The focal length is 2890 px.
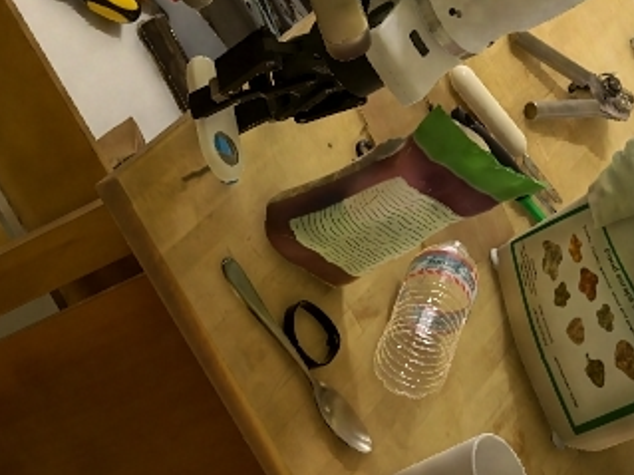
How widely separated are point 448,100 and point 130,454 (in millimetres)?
504

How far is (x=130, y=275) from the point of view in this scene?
7.747 feet

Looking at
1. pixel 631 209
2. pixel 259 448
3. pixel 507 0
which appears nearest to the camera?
pixel 507 0

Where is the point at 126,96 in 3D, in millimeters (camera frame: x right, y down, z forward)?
(-170, -126, 2577)

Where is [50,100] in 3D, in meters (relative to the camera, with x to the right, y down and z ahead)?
(-0.214, -0.110, 2.326)

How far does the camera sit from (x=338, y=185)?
228.8cm

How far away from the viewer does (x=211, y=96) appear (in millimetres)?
2177

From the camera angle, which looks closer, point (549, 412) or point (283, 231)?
point (283, 231)

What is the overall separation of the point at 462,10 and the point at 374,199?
237 millimetres

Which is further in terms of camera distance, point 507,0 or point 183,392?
point 183,392

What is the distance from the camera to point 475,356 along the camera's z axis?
2517 mm

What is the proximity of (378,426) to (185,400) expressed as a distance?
159 millimetres

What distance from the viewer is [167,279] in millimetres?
2183

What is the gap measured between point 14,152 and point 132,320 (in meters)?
0.18

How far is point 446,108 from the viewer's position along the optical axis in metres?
2.64

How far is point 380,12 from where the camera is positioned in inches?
81.83

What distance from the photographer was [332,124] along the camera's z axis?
2.46 m
